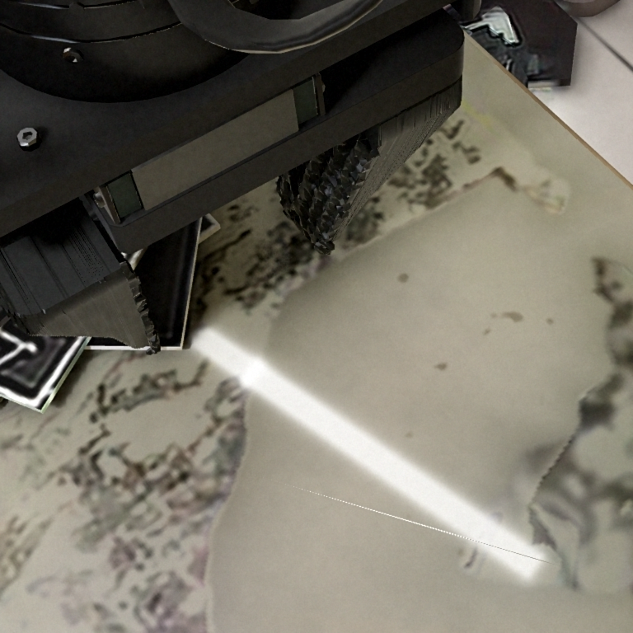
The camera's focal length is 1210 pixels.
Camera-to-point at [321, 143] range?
0.209 meters.
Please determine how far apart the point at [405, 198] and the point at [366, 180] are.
0.064 meters.
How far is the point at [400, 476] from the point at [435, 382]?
0.025 meters.
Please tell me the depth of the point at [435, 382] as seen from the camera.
0.278 meters.
